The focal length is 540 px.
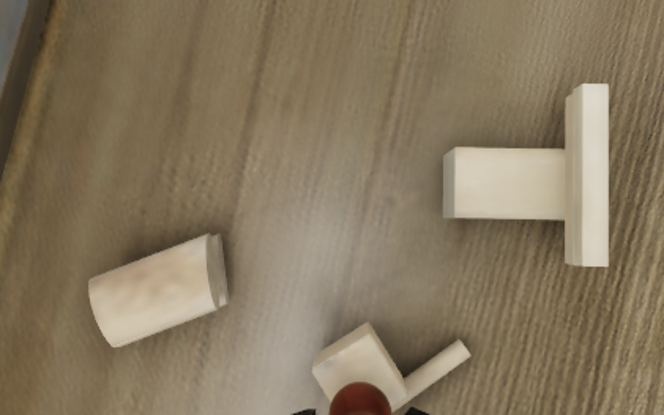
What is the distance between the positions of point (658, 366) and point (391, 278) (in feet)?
0.42

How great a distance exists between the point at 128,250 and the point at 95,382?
62mm

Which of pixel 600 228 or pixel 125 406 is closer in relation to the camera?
pixel 600 228

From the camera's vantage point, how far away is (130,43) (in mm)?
260

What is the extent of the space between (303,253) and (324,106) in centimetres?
7.0

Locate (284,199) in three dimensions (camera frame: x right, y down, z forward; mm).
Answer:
(-22, -4, 256)

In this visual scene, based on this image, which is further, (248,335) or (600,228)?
(248,335)

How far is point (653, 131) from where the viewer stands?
25.0 cm

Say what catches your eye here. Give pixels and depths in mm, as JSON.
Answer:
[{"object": "small wooden rod", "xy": [432, 371], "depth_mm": 243}, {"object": "wooden block", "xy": [524, 194], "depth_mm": 222}]

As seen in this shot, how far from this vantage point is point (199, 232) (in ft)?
0.84

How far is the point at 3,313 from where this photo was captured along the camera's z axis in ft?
0.85

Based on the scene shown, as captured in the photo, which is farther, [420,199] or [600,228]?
[420,199]

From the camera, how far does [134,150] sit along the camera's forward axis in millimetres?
259

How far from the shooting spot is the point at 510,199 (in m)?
0.22

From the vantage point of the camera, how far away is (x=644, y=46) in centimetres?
25.1

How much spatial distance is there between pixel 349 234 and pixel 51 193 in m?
0.14

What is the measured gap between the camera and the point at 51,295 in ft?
0.85

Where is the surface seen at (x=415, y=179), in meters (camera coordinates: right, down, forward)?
(0.039, -0.013, 0.253)
